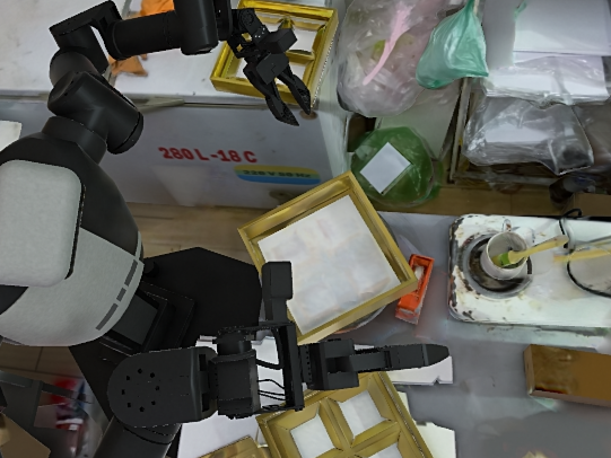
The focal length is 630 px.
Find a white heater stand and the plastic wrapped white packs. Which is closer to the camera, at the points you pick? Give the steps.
White heater stand: at (599, 249), depth ≈ 126.1 cm
Plastic wrapped white packs: at (575, 37), depth ≈ 160.1 cm
Comparison: 126.1 < 160.1
Answer: white heater stand
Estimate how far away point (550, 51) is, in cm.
161.0
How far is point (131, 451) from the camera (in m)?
0.70
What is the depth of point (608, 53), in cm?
158.5
